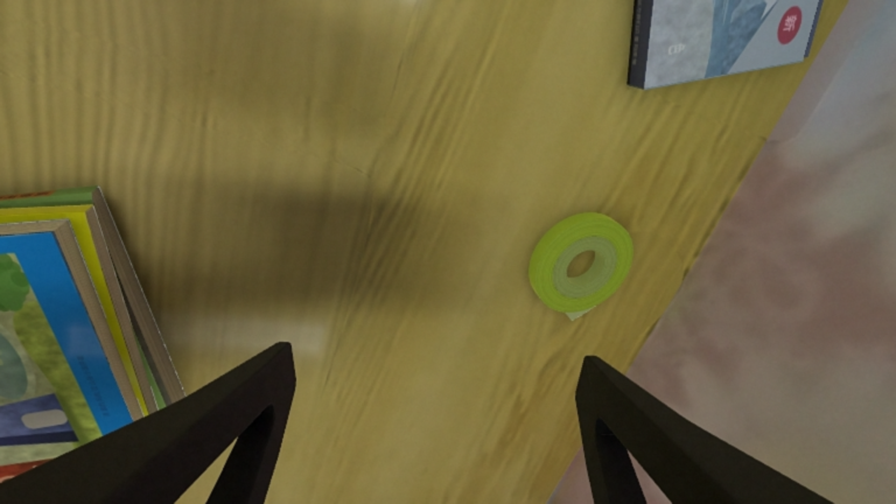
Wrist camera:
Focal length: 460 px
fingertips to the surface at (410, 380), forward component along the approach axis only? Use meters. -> About 0.146 m.
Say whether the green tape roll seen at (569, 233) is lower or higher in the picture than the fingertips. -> Higher.
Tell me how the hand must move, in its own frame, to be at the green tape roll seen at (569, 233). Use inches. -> Right 3.0 in, down 1.6 in, forward 6.3 in.
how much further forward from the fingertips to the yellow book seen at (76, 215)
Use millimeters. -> About 81 mm.
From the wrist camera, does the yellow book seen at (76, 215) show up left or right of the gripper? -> Left.
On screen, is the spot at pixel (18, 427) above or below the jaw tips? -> Below.
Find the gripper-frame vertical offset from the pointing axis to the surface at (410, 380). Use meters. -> Down 0.145 m.
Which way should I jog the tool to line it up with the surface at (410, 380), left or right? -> Left.
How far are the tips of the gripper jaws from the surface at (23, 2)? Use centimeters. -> About 20.7 cm.
